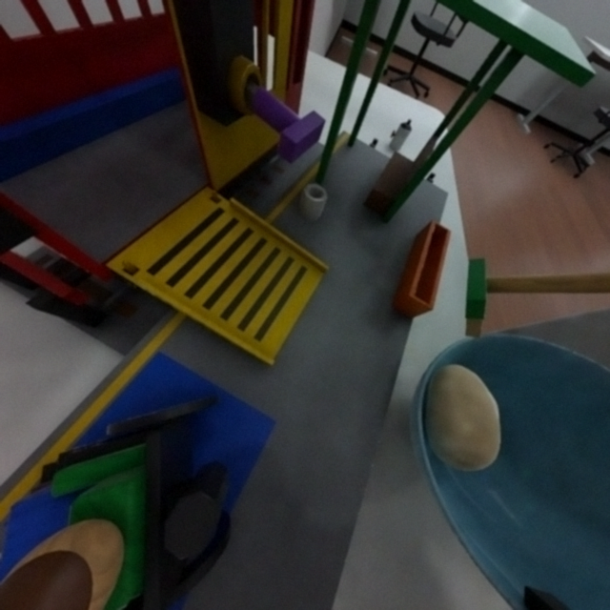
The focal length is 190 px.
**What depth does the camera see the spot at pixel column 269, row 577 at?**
~4.0 in

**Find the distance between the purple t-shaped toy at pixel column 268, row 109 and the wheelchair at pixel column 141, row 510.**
~7.1 in

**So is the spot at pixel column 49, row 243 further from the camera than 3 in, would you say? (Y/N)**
Y

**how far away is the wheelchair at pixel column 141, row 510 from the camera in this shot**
~2.3 in

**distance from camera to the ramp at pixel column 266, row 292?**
~5.9 in

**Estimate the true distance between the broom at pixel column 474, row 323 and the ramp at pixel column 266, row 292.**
~5.3 in

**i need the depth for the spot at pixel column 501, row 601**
~6.1 in

